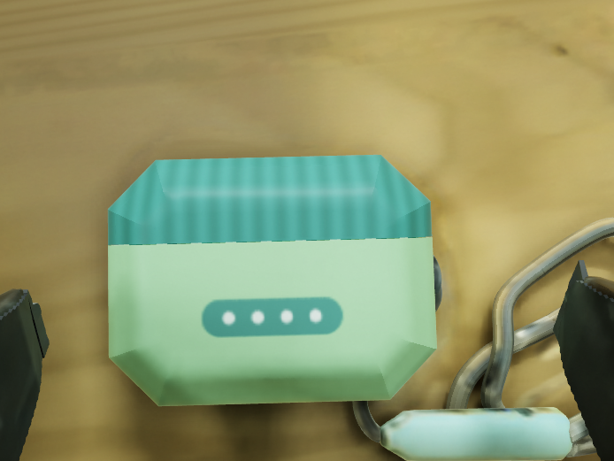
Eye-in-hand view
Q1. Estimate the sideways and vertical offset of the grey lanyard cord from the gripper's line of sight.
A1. 4.6 cm right; 2.2 cm down

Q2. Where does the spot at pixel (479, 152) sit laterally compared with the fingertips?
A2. 4.0 cm right

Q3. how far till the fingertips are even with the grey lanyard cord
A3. 1.7 cm

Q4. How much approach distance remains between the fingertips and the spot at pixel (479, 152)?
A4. 4.2 cm

